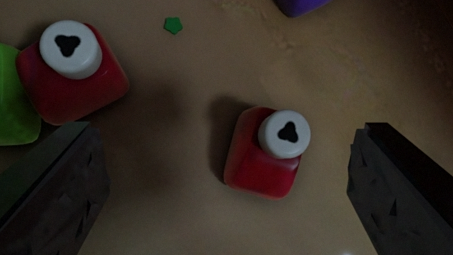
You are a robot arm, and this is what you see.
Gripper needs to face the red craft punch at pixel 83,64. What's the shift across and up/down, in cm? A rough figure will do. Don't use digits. Left: four centimetres, up: one centimetre
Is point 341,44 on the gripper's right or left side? Right
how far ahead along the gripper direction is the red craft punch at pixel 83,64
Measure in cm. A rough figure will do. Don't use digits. Four centimetres
